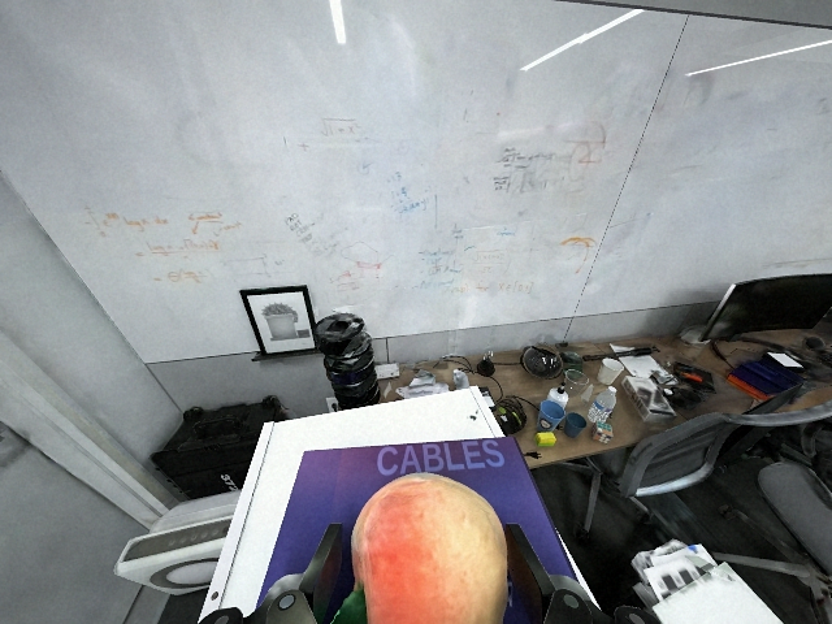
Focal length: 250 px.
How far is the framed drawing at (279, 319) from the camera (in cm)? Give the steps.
Actual size ≈ 26.6 cm
Endpoints: (251, 323), (314, 315)
Size in the image = √((314 - 251)² + (323 - 315)²) = 64 px
Distance = focal length × actual size / size in the image = 250 × 26.6 / 64 = 103.9 cm
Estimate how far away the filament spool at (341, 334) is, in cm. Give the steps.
Actual size ≈ 20.8 cm
Endpoints: (313, 334), (365, 334)
Size in the image = 365 - 313 = 52 px
Distance = focal length × actual size / size in the image = 250 × 20.8 / 52 = 100.0 cm
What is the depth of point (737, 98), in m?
1.016
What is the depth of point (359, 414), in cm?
36.1
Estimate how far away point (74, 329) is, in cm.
89.7
